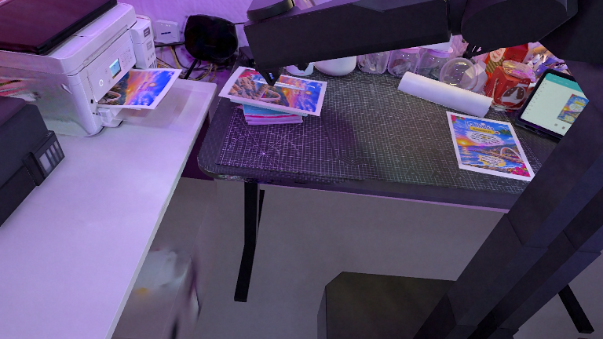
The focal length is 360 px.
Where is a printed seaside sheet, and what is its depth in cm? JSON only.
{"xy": [498, 148], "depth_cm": 106.8}
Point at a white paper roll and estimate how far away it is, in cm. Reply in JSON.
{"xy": [441, 95], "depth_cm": 122.0}
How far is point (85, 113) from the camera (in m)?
0.90
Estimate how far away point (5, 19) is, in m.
0.86
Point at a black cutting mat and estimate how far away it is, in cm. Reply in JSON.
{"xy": [388, 137], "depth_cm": 105.6}
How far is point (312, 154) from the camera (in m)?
0.96
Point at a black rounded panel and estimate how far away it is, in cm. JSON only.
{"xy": [202, 36], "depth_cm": 137.0}
